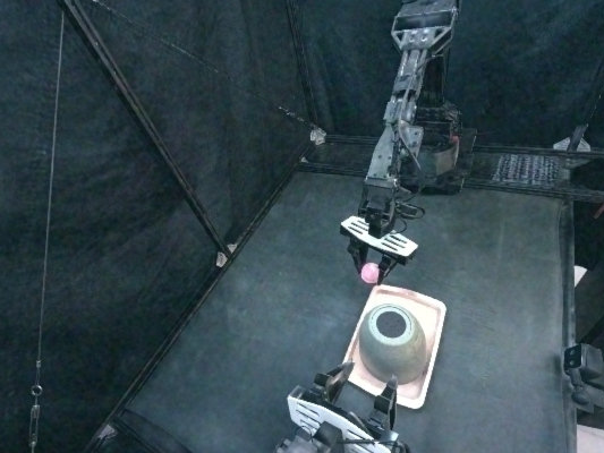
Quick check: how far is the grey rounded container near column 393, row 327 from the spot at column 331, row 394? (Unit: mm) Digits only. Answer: 148
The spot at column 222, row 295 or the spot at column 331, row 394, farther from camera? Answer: spot at column 222, row 295
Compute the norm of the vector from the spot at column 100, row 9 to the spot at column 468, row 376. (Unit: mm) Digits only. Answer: 872
